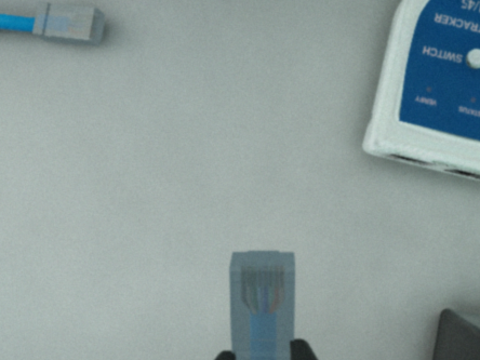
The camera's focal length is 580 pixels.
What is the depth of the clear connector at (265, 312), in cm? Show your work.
Actual size ≈ 1.2 cm
Opposite edges: (230, 312), (295, 312)
Apparent size = 295 − 230 = 65 px
Distance from the camera = focal length × actual size ÷ apparent size = 580 × 1.2 ÷ 65 = 10.7 cm
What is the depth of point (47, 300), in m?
0.208
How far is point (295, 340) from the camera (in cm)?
10.8
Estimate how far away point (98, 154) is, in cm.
20.9
